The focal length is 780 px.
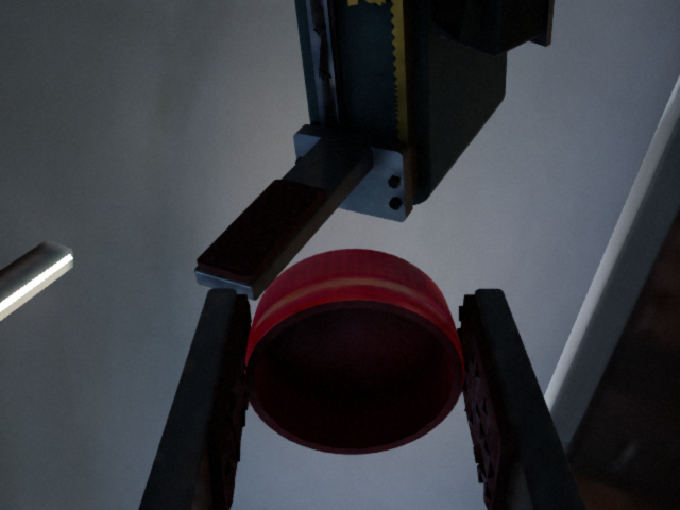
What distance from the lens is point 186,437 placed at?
11.5 centimetres

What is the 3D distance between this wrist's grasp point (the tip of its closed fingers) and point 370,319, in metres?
0.004

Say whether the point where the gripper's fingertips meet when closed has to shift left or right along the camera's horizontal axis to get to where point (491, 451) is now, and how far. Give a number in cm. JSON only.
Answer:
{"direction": "right", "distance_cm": 2.1}

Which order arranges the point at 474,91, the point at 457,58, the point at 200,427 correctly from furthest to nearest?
the point at 474,91 > the point at 457,58 > the point at 200,427

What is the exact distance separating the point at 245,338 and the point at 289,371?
27 mm

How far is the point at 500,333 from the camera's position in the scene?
0.137 meters

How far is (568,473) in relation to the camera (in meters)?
0.109

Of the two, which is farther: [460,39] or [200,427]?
[460,39]

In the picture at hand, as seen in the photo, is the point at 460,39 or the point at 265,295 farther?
the point at 460,39

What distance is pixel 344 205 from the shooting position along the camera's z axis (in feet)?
0.836

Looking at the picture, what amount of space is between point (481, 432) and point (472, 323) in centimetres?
2.1

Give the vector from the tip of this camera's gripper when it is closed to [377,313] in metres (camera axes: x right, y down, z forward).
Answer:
(0.004, -0.003, 0.002)

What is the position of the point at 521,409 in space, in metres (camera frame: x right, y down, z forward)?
(0.028, 0.024, 0.120)

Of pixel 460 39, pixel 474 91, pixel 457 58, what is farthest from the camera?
pixel 474 91

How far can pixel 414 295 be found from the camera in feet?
0.456

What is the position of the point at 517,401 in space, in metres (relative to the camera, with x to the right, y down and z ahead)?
(0.028, 0.023, 0.122)

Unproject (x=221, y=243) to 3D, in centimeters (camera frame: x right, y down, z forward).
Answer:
(-3.0, -0.3, 20.0)

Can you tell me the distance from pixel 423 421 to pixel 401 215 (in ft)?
0.337

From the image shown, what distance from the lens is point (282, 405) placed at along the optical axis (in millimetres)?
157

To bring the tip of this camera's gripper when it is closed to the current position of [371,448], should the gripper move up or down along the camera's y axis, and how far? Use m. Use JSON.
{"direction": "down", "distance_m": 0.024}

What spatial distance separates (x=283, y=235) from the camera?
0.201 m

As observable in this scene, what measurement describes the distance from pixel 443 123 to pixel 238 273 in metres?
0.095

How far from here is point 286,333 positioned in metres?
0.158

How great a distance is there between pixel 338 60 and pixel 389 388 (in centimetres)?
11.3

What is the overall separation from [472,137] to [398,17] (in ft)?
0.250

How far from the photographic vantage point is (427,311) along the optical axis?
0.137 metres
